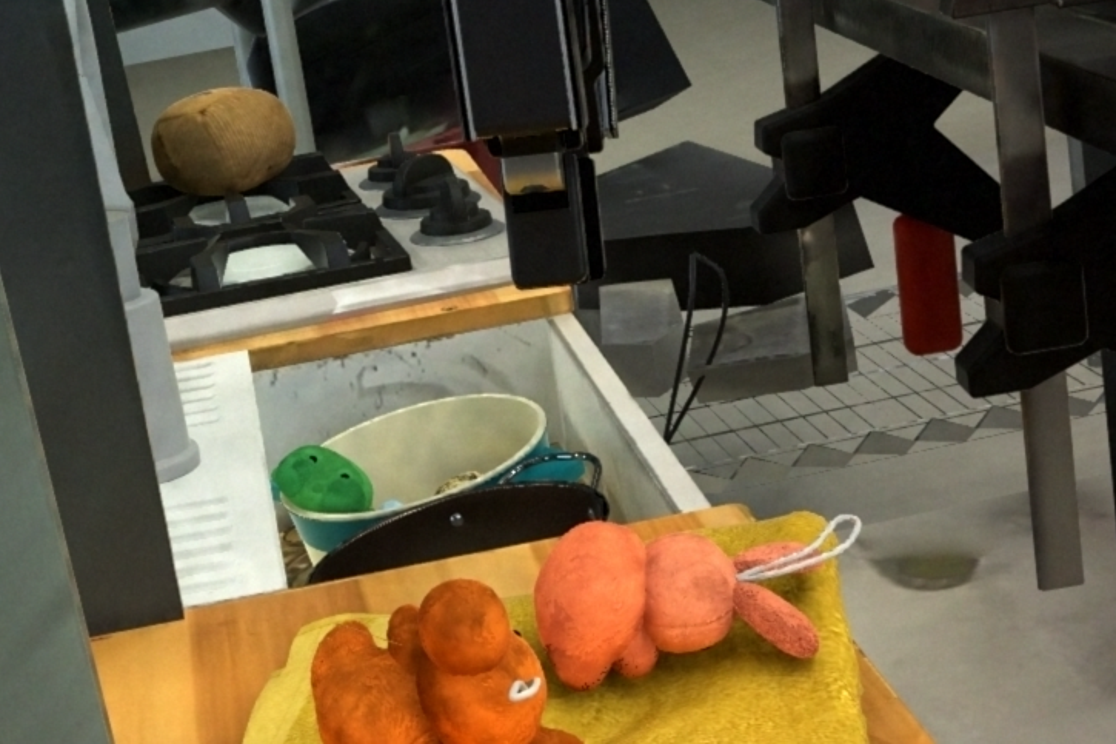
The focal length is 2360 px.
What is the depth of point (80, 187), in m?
0.785
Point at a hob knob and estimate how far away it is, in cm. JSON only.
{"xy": [450, 211], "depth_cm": 123.6}
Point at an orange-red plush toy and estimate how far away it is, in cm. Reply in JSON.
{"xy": [596, 592], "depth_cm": 65.1}
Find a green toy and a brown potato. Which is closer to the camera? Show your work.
Green toy: at (320, 489), depth ≈ 101.2 cm
Brown potato: at (233, 147), depth ≈ 132.9 cm
Depths: 101.2 < 132.9
Answer: green toy
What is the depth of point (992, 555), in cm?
221.9
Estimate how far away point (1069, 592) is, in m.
2.112
